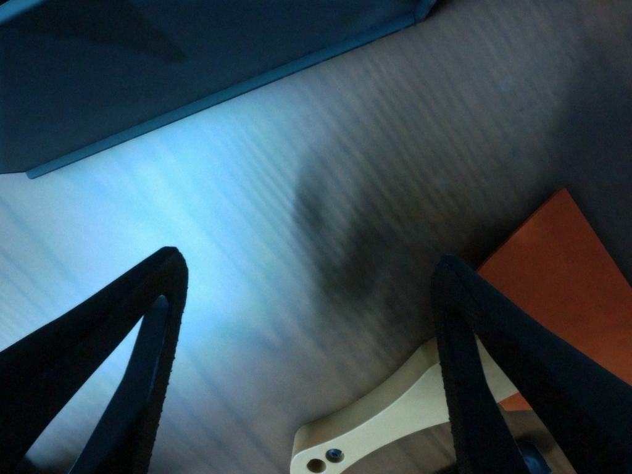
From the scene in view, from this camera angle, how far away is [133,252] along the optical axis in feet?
0.498

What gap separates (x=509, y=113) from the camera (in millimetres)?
120

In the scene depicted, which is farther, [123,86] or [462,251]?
[462,251]

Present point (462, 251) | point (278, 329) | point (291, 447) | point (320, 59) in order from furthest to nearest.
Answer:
point (291, 447), point (278, 329), point (462, 251), point (320, 59)

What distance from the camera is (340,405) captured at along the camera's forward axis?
6.65 inches

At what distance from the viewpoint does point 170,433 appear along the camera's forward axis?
186 millimetres

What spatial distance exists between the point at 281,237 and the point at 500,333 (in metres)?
0.099

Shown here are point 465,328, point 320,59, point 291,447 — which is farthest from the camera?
point 291,447

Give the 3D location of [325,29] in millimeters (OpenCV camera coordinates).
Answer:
(3, -67, 99)

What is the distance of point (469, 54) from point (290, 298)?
0.127 m

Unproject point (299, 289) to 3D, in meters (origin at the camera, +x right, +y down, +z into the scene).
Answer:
(-0.008, 0.026, 0.150)

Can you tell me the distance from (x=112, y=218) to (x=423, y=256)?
0.487 feet

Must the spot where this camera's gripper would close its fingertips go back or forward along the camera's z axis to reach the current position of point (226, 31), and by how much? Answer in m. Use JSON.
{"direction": "back", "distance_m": 0.017}

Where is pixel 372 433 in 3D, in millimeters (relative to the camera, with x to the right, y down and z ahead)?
(28, 97, 151)

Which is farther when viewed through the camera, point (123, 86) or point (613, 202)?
point (613, 202)

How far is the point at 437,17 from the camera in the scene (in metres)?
0.113

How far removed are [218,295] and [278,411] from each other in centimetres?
7.7

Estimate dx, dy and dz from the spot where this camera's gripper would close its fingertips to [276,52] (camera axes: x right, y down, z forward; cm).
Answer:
(-1.2, -7.0, 0.8)

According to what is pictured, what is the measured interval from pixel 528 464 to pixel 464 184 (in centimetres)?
14.5

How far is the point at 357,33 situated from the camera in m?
0.111

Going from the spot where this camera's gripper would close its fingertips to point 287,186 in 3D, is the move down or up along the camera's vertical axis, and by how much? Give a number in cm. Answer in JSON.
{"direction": "up", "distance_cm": 3.1}

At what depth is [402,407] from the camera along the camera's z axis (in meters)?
0.145

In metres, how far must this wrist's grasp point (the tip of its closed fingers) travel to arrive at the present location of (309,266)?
0.051

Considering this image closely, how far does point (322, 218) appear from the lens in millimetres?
139

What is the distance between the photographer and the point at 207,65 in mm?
94

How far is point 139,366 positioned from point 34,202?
0.124 metres

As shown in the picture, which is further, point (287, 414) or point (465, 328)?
point (287, 414)
